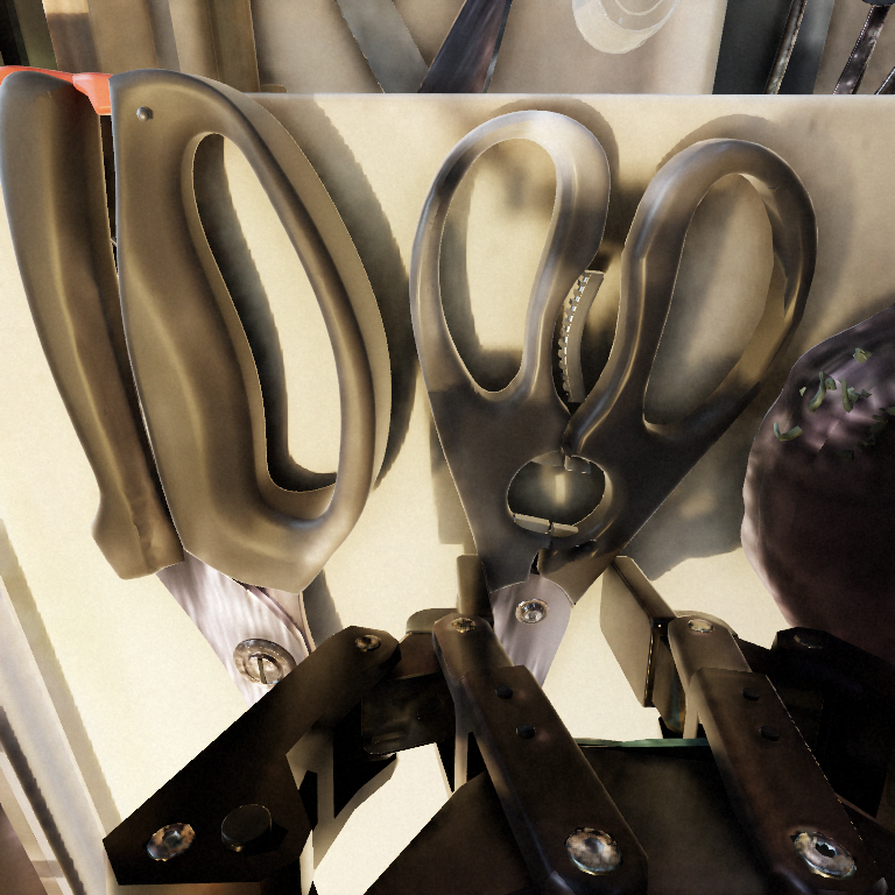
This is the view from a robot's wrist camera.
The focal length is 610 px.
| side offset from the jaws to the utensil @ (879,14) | Right: 12.8cm. |
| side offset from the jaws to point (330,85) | Left: 7.0cm. |
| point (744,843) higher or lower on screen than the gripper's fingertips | Lower. |
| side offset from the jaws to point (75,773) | Left: 14.6cm. |
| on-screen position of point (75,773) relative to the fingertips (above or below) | Below. |
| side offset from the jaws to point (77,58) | Left: 12.9cm. |
